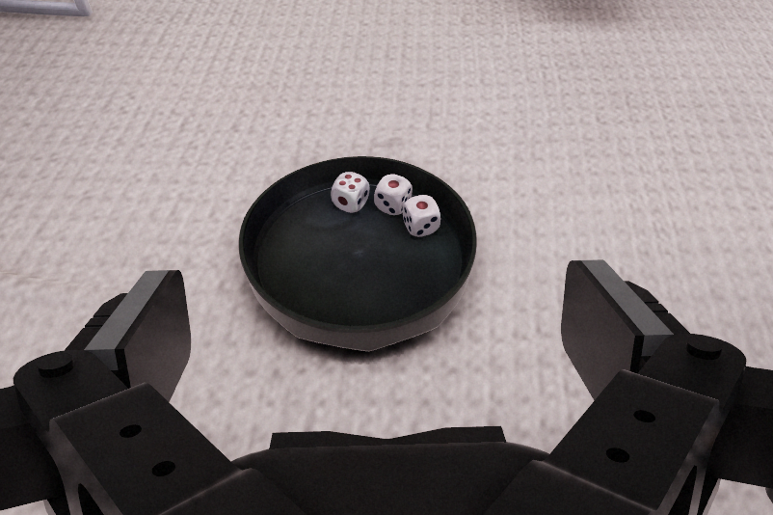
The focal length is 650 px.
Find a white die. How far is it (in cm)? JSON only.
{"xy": [351, 190], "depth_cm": 24.0}
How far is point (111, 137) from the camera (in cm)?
28.9
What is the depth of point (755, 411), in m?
0.097
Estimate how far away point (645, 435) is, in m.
0.075
